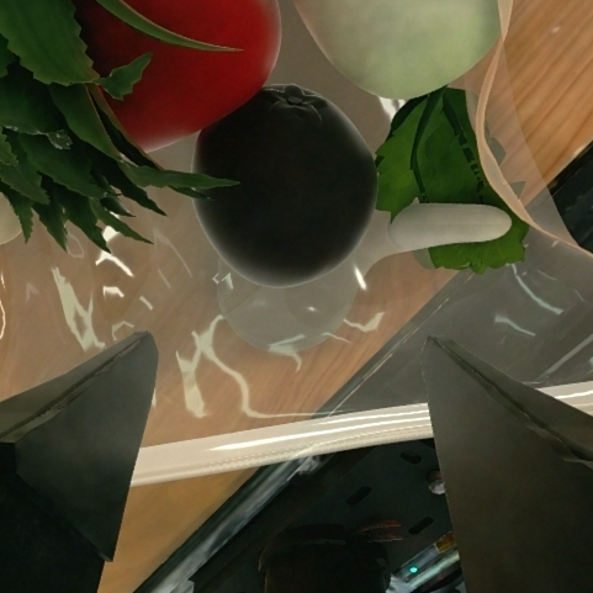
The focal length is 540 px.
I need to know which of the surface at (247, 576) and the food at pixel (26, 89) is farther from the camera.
surface at (247, 576)

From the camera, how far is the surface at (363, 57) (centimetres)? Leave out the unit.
13

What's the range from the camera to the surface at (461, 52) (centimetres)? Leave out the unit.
13

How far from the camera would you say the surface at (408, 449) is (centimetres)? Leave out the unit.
24

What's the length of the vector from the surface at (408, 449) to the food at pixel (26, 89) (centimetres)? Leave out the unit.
21

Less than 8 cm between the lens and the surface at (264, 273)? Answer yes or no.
no

